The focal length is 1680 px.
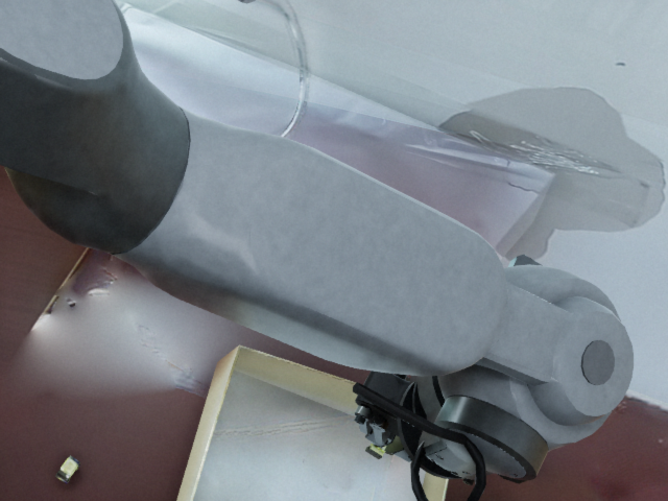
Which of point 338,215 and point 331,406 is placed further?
point 331,406

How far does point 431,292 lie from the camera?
2.486 ft

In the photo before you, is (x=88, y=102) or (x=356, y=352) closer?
(x=88, y=102)

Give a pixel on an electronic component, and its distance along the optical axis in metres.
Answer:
[71, 461], 1.107 metres

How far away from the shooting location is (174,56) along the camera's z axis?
1.050m

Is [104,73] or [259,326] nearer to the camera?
[104,73]

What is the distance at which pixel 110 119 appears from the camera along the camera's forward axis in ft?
2.129

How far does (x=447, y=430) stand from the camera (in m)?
0.825

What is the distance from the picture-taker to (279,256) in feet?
2.321

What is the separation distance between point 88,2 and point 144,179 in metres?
0.075

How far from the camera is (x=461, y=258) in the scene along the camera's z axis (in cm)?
76.8

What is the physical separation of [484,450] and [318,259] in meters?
0.166

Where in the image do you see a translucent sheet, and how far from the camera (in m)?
(253, 86), 1.055 m

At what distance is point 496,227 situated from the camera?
44.22 inches

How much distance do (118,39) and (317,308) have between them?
0.488ft

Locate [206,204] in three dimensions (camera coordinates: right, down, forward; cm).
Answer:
(-5.3, -1.9, 69.9)

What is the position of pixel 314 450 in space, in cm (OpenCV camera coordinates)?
(-1.3, 13.8, 116.1)

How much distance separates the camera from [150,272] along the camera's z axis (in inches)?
28.77

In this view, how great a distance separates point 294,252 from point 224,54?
1.168 feet
